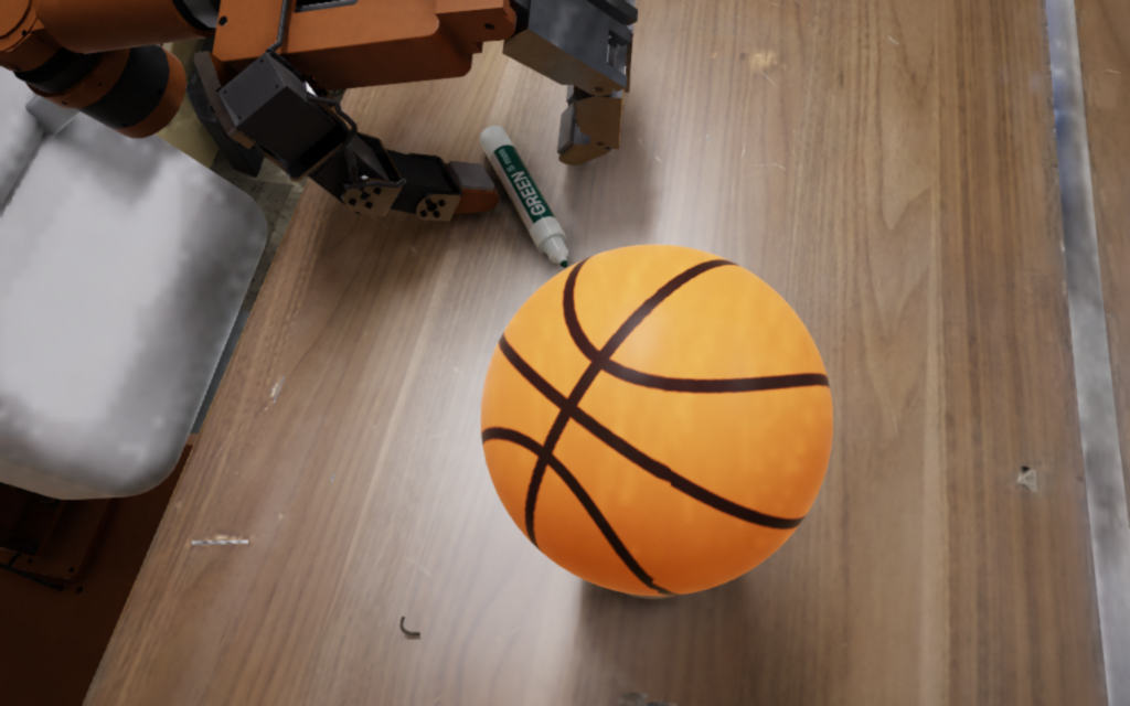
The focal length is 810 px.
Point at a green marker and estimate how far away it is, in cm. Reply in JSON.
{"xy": [540, 232], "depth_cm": 47.4}
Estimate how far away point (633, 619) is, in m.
0.390
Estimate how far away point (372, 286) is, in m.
0.489
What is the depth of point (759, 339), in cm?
22.9
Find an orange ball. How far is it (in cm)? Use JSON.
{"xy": [668, 406], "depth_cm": 21.7}
